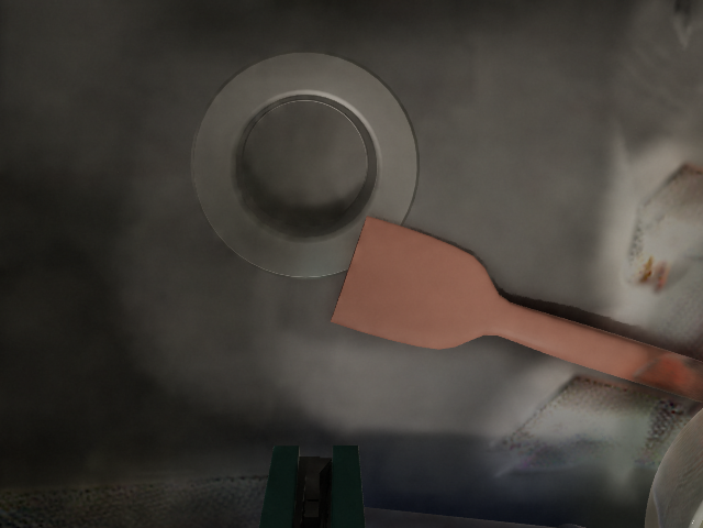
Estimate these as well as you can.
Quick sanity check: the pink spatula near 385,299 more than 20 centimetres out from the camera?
Yes
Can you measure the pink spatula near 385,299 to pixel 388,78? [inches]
Roughly 3.3 inches
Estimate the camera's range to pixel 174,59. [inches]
Roughly 10.6 inches
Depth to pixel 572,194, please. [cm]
Roughly 29.2 centimetres
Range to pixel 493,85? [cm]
Roughly 28.0 centimetres
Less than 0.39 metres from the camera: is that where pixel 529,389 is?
Yes
